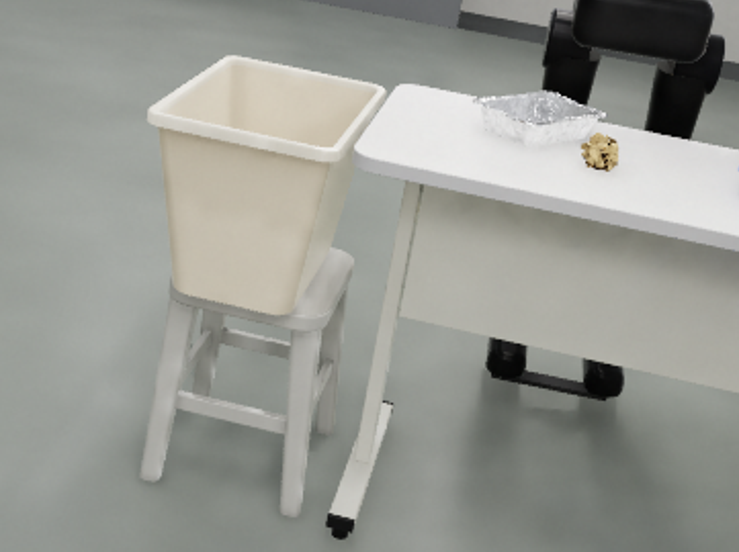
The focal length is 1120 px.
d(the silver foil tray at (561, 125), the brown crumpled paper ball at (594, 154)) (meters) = 0.13
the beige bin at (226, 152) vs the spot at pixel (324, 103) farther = spot at pixel (324, 103)
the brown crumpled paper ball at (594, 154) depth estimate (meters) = 1.86
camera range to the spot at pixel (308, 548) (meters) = 2.05
